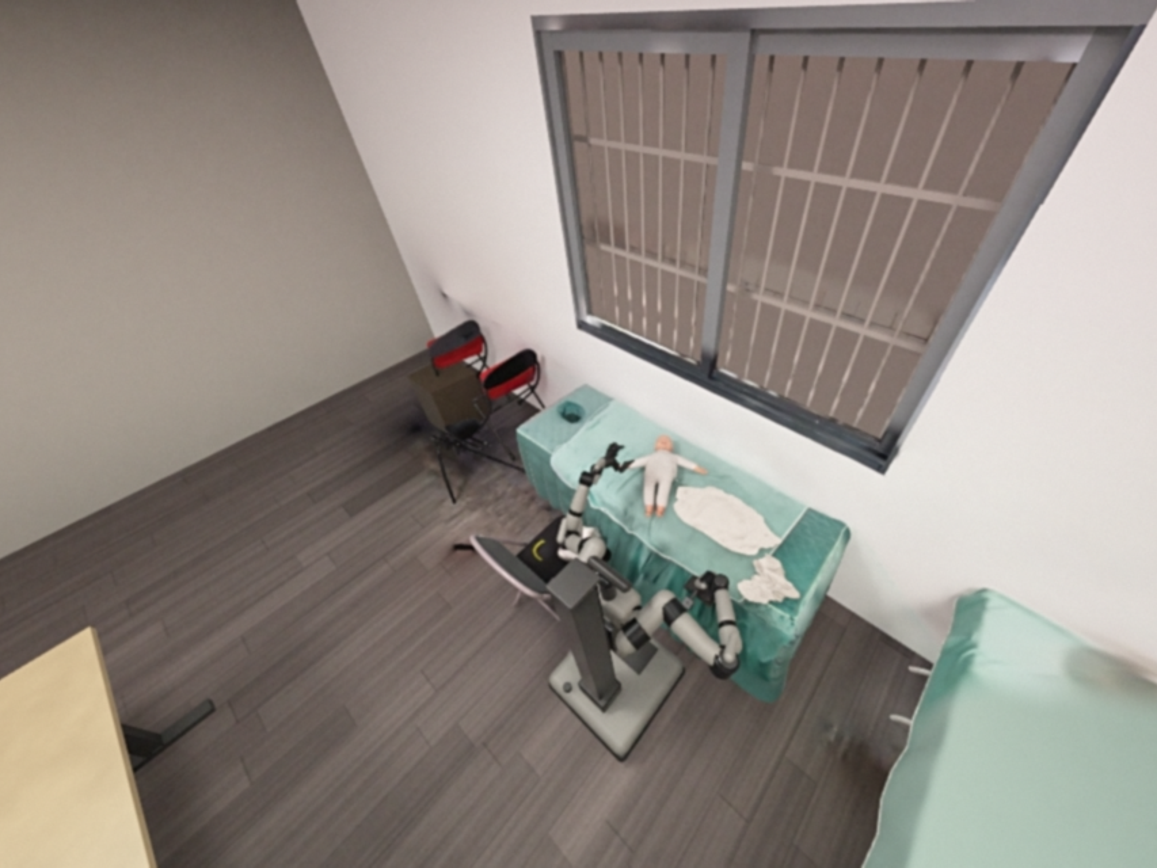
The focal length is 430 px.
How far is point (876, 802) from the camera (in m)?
1.816
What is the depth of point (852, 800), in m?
1.821
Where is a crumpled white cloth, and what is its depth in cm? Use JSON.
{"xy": [772, 575], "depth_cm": 180.1}
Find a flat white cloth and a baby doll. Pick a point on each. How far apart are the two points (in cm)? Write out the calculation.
Flat white cloth: pixel (718, 510), depth ≈ 209.2 cm
Baby doll: pixel (666, 468), depth ≈ 218.8 cm
Difference in the image plane ≈ 31.3 cm
Depth difference = 218.8 - 209.2 = 9.6 cm
Straight-line distance = sqrt(difference in the image plane^2 + depth difference^2) = sqrt(31.3^2 + 9.6^2) = 32.7 cm
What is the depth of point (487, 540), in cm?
192.9
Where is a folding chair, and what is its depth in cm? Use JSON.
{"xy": [522, 567], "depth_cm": 187.3}
